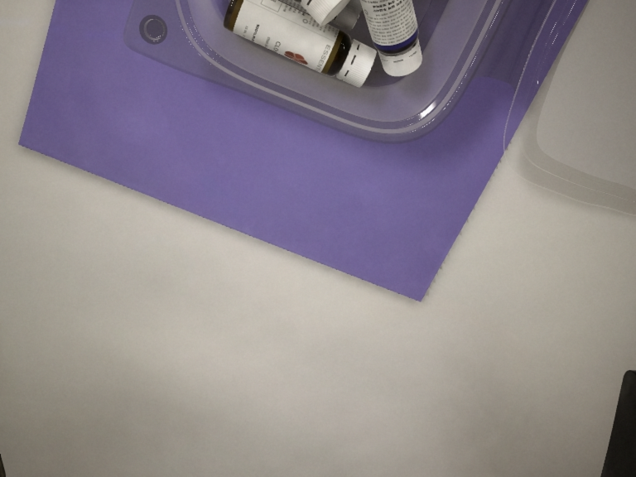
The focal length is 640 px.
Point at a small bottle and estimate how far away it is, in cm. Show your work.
Location: (315, 47)
Edge pixels: (228, 4), (346, 58)
Span in pixels = sqrt((346 - 228)^2 + (58 - 4)^2) = 130 px
Physical span: about 6.4 cm
Depth = focal length * physical span / span in pixels = 640 * 6.4 / 130 = 31.5 cm
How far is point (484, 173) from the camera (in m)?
0.376
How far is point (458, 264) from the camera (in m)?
0.401
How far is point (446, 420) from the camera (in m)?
0.447
